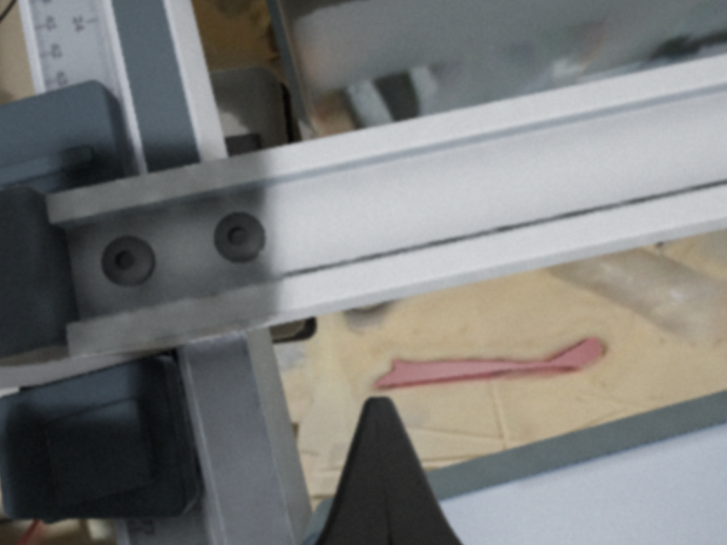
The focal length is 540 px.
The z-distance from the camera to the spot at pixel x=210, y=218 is 96 millimetres.
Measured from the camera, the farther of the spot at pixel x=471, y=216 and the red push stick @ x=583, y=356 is the red push stick @ x=583, y=356.
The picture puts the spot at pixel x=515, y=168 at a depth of 97 millimetres.
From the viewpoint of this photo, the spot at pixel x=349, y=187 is 96 millimetres away.
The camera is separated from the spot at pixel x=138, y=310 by 89 millimetres.
